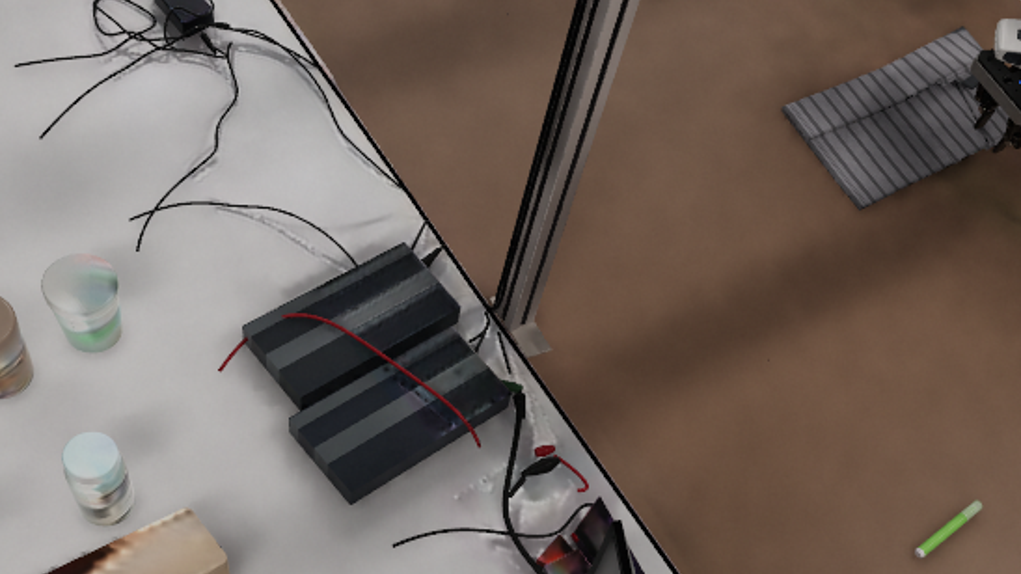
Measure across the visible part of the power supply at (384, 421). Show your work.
Real size ≈ 16.3 cm
Endpoints: (316, 463), (430, 393)
Size in pixels = √((430 − 316)² + (463 − 393)²) = 134 px
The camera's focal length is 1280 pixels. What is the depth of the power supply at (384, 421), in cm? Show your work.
Distance = focal length × real size ÷ size in pixels = 1280 × 16.3 ÷ 134 = 155.7 cm
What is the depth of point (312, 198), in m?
1.75
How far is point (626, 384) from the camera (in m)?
1.73
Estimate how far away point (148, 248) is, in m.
1.65
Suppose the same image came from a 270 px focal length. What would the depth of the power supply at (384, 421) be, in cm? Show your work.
Distance = focal length × real size ÷ size in pixels = 270 × 16.3 ÷ 134 = 32.8 cm
